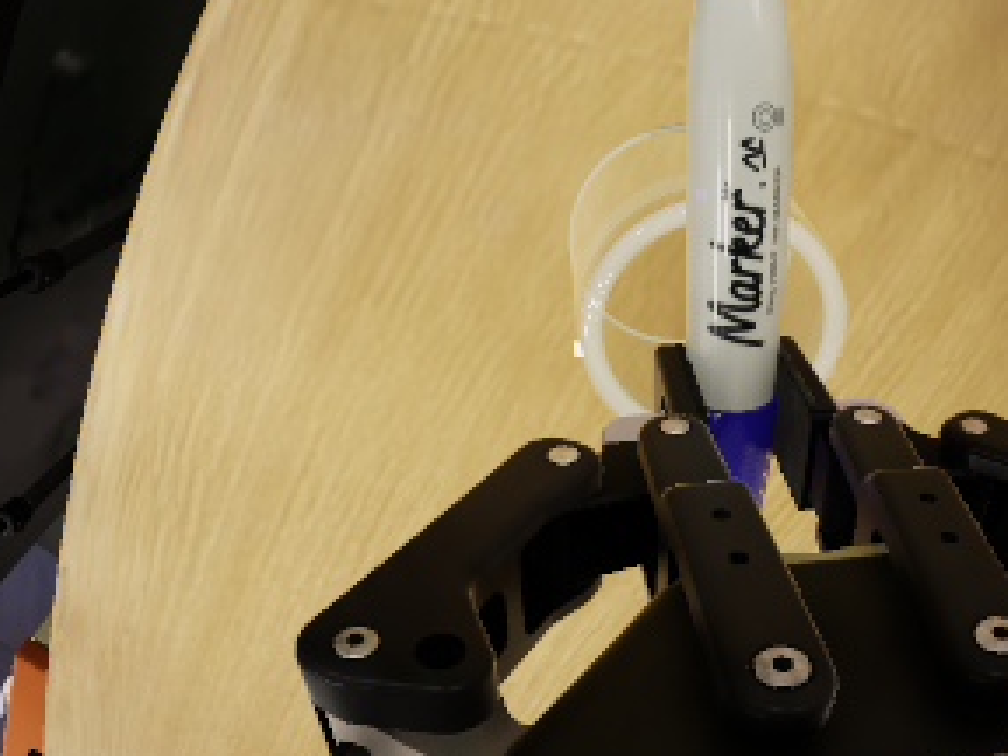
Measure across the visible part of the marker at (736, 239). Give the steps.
Physical size ≈ 1.9 cm
Edges: (686, 239), (787, 239)
Apparent size = 787 - 686 = 101 px
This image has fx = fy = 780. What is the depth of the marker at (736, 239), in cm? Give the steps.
Depth = focal length × physical size / apparent size = 780 × 1.9 / 101 = 14.7 cm
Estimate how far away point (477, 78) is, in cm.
26.0
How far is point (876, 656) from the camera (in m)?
0.08
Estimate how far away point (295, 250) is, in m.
0.29
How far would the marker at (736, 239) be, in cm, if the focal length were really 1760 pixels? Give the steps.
Depth = focal length × physical size / apparent size = 1760 × 1.9 / 101 = 33.1 cm
